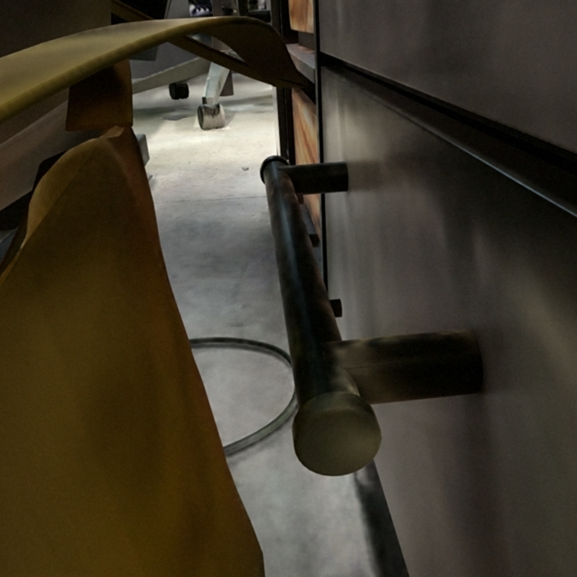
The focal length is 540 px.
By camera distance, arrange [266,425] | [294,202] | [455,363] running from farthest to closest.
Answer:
[266,425] → [294,202] → [455,363]

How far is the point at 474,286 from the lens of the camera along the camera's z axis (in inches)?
4.56

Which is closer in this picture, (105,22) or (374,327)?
(105,22)

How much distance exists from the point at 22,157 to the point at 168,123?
140.0cm

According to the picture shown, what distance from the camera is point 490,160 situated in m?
0.11

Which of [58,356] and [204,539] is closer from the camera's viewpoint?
[58,356]

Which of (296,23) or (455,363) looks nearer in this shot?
(455,363)

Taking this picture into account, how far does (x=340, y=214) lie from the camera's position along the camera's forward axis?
293 millimetres

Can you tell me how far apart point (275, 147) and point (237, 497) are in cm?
104.8

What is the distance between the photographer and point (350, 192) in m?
0.26

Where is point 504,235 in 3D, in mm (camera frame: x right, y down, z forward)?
(39, -10, 99)

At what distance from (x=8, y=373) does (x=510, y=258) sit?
0.272ft

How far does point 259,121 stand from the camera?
4.747 ft

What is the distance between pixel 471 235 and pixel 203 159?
1017 mm

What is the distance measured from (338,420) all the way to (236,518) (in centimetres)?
6.3

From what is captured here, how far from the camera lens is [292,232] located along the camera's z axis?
0.600 feet

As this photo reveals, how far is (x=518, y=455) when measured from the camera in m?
0.10

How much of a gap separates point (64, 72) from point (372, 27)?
15.1cm

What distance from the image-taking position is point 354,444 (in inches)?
3.98

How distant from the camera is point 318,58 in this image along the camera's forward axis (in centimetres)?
31.8

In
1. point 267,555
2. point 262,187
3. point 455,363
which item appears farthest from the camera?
point 262,187

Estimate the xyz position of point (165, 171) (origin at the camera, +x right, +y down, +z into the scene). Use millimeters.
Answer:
(-227, -217, 1006)

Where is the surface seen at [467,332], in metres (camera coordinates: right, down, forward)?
(0.039, 0.010, 0.119)
